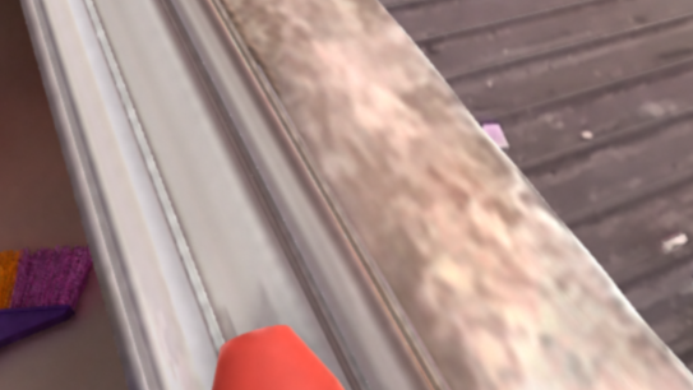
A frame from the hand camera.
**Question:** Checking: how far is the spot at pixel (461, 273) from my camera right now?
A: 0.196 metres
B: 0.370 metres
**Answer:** A

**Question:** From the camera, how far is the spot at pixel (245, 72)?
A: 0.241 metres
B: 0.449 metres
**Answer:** A

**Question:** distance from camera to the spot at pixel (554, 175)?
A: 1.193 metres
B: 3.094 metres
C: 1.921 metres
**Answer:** C

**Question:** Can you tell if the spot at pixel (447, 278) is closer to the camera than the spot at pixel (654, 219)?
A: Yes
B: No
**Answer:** A

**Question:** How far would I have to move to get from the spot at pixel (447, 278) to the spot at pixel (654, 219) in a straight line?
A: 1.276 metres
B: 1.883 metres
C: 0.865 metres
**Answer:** B

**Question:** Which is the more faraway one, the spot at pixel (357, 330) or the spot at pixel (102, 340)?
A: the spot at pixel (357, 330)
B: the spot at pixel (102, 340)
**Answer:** B

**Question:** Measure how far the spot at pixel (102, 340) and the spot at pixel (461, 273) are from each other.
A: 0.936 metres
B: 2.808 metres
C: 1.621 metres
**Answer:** A

